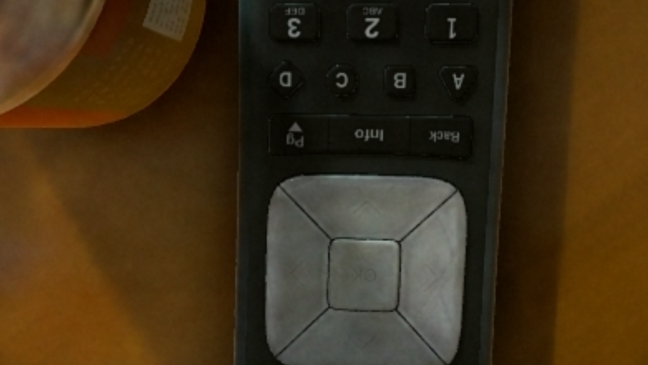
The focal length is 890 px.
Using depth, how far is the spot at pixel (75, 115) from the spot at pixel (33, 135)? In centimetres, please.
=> 4.2
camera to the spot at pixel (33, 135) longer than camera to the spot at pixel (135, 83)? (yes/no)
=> Yes.
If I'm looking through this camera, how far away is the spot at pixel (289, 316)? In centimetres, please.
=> 15.7
